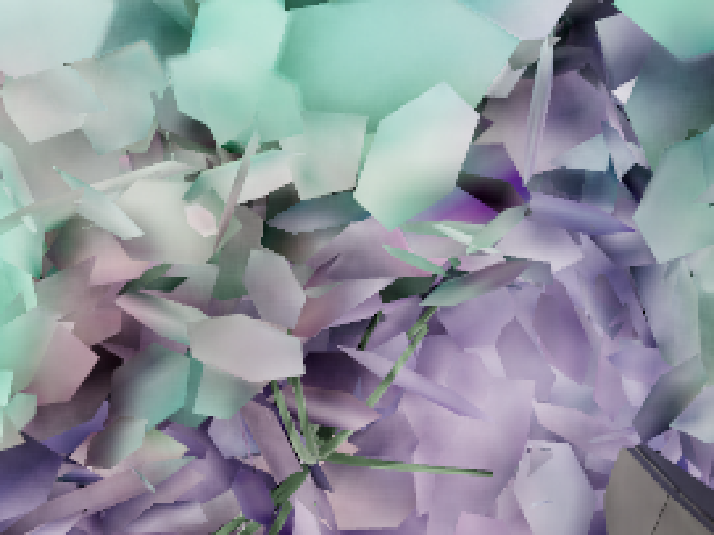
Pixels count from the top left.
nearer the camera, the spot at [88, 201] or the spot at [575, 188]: spot at [88, 201]
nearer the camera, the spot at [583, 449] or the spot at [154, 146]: spot at [154, 146]
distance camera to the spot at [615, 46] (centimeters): 13.4
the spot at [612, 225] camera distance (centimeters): 15.3
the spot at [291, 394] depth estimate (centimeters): 15.2
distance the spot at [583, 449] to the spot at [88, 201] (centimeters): 7.6
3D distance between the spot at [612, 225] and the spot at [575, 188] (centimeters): 0.6
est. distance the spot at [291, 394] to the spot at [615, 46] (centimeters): 5.5
